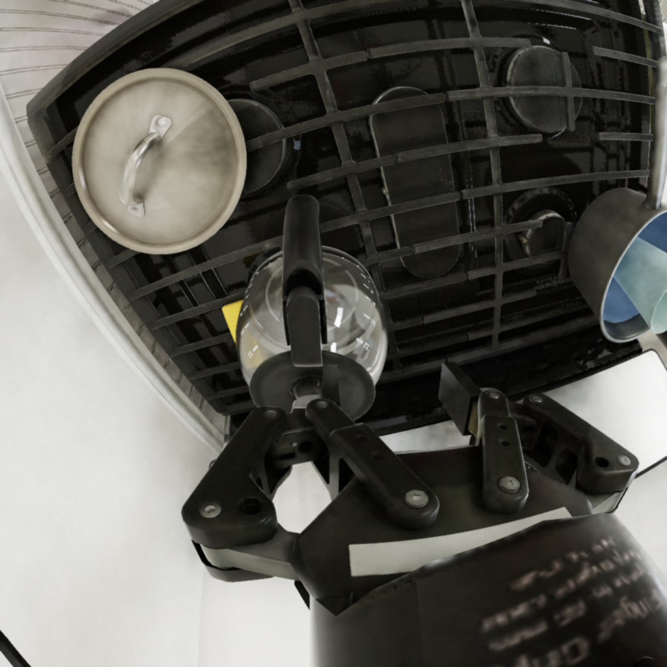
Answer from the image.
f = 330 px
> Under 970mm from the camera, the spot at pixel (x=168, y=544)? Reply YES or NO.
YES
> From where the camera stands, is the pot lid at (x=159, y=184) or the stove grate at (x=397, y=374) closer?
the pot lid
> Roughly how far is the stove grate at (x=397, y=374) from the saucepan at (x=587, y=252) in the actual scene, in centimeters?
30.5cm
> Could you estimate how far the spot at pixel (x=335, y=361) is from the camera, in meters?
0.238m
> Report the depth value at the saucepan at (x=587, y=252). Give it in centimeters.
28.4cm
